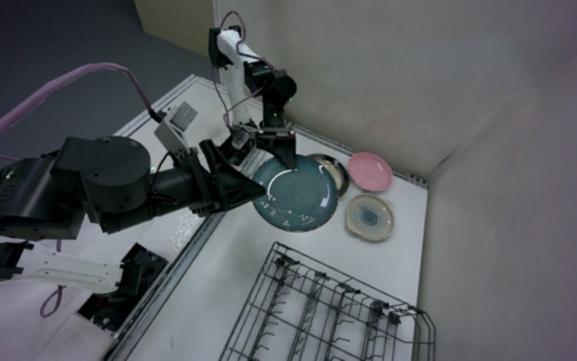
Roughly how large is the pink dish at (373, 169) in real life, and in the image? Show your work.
Real size ≈ 19.8 cm
Edge pixels: (348, 161), (391, 182)
Size in the image = √((391 − 348)² + (182 − 161)²) = 48 px
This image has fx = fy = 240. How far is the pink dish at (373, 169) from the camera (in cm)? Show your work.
Distance from the camera = focal length × real size / size in the image = 240 × 19.8 / 48 = 99.0 cm
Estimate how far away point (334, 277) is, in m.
0.780
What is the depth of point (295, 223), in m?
0.533
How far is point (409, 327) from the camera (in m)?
0.731
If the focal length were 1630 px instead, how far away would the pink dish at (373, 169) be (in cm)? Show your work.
Distance from the camera = focal length × real size / size in the image = 1630 × 19.8 / 48 = 672.4 cm
